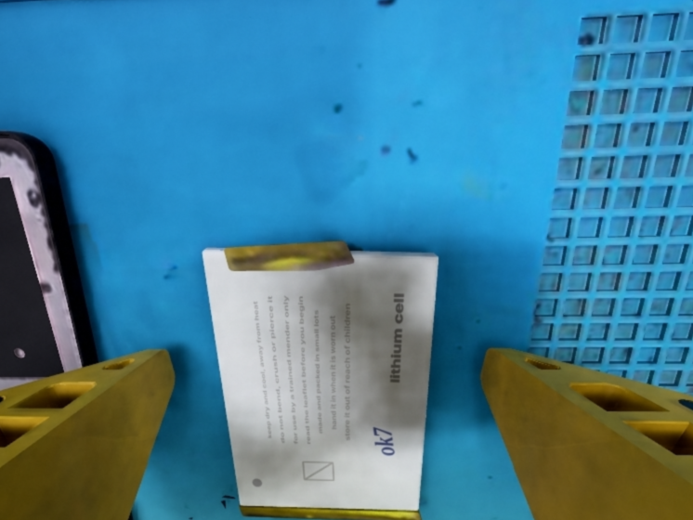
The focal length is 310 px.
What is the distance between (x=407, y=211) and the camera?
91 millimetres

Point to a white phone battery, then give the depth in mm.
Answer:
(316, 440), 107 mm

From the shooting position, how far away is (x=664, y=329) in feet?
0.361

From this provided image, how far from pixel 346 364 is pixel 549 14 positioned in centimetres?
10.6

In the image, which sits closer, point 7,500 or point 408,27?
point 7,500

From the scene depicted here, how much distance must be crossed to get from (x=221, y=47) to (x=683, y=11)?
0.367 feet

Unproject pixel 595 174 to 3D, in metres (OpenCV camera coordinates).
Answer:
(0.067, -0.024, 0.093)

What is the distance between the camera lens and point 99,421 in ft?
0.207

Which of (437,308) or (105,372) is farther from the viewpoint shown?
(437,308)

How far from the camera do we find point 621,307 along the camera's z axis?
0.106 m

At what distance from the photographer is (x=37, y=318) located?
8.4 centimetres

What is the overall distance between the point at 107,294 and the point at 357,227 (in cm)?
8.2

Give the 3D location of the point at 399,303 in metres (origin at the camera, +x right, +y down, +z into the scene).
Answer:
(0.014, 0.012, 0.093)

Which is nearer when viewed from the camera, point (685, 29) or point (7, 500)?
point (7, 500)

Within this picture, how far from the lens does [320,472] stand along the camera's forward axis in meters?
0.112

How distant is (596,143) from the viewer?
0.296 feet

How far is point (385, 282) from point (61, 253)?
93 mm

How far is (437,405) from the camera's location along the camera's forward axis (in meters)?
0.113
